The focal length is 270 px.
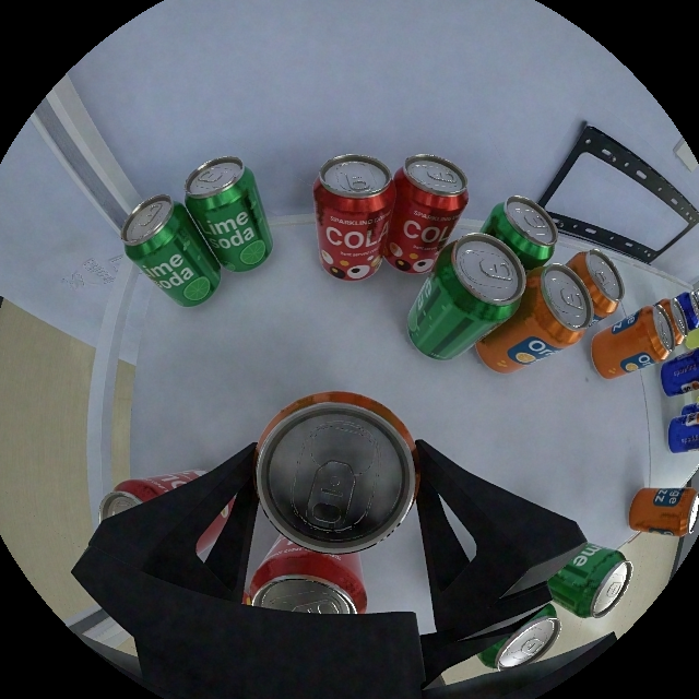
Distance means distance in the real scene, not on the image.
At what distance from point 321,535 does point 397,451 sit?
41 mm

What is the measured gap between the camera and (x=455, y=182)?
7.07 inches

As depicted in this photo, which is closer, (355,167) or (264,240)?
(355,167)

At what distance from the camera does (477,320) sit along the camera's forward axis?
0.512ft

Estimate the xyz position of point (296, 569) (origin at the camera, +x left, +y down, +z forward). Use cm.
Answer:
(2.6, 10.9, 10.2)

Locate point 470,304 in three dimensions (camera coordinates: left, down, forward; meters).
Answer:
(-0.072, -0.027, 0.151)

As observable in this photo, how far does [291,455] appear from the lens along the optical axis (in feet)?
0.29

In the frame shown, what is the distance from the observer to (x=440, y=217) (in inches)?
7.43

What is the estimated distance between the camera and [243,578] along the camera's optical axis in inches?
2.81

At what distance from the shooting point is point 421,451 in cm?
9.9

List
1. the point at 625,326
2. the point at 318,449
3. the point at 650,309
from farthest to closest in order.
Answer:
the point at 625,326
the point at 650,309
the point at 318,449

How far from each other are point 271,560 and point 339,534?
0.223 ft

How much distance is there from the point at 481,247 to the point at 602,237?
0.45 metres

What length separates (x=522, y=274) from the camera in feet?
0.49

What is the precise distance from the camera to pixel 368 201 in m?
0.17

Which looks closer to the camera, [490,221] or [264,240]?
[490,221]

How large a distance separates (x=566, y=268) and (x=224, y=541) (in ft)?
0.86
